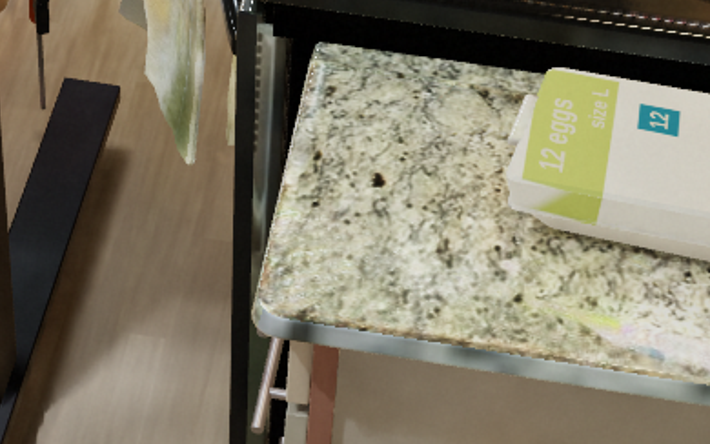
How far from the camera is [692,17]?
1605 mm

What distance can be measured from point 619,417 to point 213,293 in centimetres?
110.2

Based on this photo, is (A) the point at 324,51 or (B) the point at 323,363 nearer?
(B) the point at 323,363

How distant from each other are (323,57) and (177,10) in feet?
1.164

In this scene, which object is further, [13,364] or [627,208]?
[13,364]

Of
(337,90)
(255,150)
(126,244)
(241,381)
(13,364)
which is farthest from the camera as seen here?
(126,244)

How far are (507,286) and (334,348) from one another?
0.449 feet

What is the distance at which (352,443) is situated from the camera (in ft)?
5.250

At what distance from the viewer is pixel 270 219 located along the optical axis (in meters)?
1.807

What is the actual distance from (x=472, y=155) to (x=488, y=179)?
0.087 ft

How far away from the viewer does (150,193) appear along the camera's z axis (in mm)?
2671

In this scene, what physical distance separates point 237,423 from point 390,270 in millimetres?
596

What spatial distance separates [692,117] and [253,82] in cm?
37.6

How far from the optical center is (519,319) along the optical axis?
1458mm

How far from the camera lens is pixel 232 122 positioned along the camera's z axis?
6.533 ft

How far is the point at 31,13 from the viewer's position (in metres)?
2.001

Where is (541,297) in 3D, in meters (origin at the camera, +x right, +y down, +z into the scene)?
(0.134, 0.054, 1.473)

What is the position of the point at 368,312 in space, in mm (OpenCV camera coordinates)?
(10, 64, 1454)

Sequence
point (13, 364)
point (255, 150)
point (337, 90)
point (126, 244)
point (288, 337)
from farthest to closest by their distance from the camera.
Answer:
point (126, 244) > point (13, 364) > point (255, 150) > point (337, 90) > point (288, 337)

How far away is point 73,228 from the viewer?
2.512 m

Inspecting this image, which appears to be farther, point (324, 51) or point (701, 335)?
point (324, 51)

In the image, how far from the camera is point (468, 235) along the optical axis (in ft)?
4.948

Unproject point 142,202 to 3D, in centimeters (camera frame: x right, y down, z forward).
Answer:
(-27.6, -2.5, 265.9)
